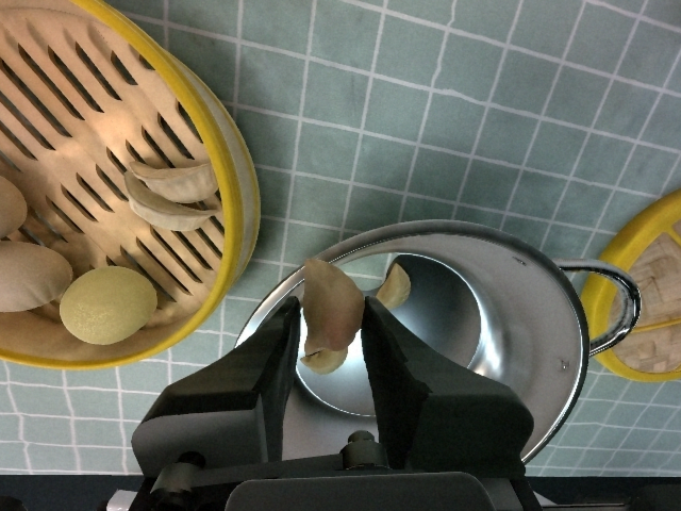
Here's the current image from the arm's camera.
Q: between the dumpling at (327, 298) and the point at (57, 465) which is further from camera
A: the point at (57, 465)
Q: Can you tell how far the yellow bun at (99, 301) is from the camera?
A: 6.3 in
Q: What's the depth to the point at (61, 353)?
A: 6.9 in
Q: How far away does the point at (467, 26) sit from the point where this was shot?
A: 7.4 in
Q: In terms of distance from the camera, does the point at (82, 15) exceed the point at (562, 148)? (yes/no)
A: no
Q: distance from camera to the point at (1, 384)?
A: 9.4 in
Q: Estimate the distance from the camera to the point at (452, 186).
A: 8.8 in
